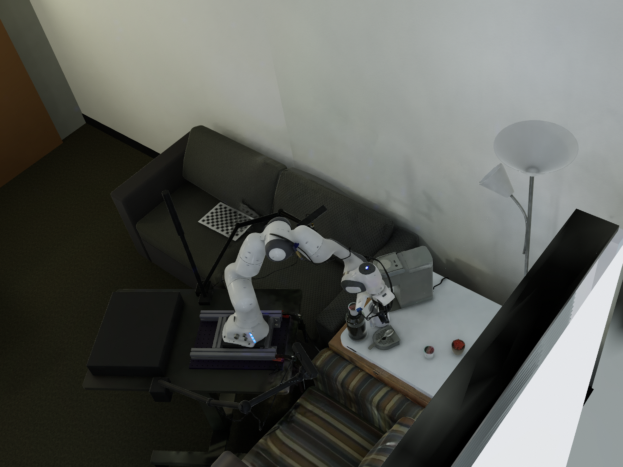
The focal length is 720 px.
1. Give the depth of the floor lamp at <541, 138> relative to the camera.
8.3ft
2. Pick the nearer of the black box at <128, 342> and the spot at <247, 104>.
the black box at <128, 342>
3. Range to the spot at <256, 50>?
12.5ft
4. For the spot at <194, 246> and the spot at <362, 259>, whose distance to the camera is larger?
the spot at <194, 246>
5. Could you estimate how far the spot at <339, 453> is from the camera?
10.8ft
